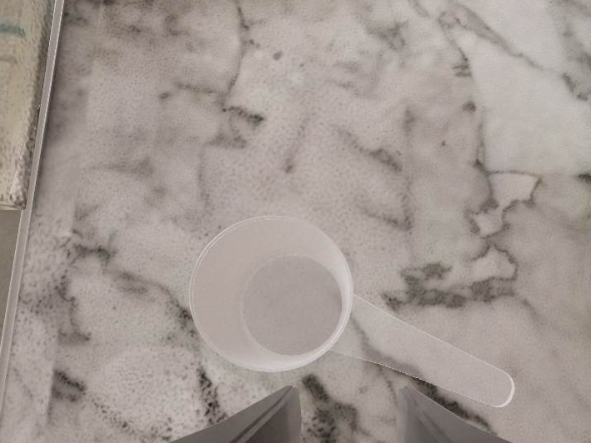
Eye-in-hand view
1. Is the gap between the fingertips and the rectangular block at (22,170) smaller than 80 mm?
No.
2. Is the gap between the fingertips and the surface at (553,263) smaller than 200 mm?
Yes.
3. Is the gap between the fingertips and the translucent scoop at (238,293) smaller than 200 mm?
Yes.
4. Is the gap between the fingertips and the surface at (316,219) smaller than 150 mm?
Yes.
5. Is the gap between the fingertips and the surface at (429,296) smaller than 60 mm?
No.
